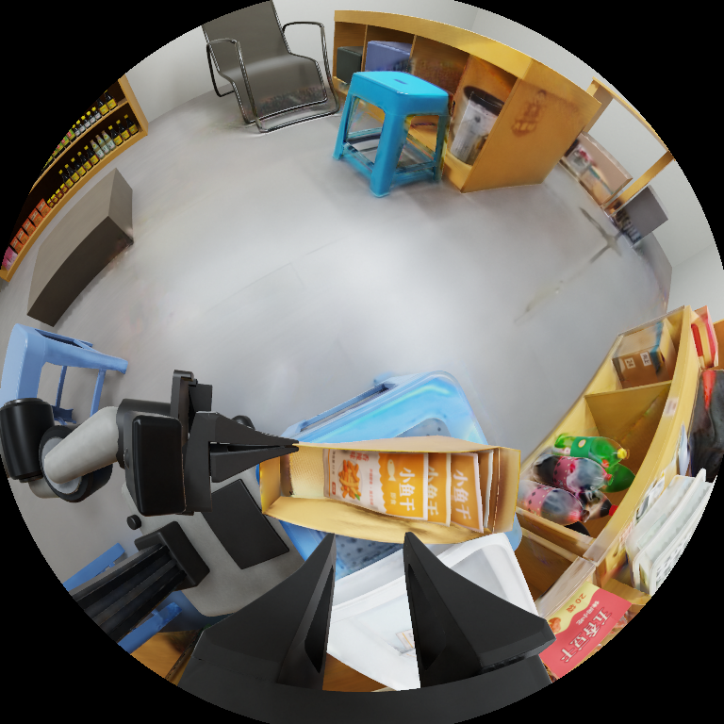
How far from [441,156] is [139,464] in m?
1.251

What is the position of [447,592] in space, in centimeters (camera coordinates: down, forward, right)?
(6.2, 4.7, 2.3)

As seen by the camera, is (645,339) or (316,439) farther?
(645,339)

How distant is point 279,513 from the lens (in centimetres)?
20.0

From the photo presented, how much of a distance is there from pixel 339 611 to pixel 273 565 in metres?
0.425

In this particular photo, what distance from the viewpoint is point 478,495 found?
0.155 meters

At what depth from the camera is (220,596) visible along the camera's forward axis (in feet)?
1.296

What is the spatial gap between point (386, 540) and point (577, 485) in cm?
67.7

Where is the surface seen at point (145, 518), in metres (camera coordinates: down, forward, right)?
(0.418, 0.419, -0.576)

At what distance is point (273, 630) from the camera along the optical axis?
0.103 ft

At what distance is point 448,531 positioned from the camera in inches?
6.37

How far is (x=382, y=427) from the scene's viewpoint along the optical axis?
10.87 inches

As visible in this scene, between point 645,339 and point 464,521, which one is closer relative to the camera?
point 464,521

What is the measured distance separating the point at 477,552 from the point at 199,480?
31.8cm

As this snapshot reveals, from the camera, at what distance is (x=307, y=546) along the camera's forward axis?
24.0cm

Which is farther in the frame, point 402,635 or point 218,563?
point 218,563

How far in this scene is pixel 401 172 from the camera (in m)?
0.817

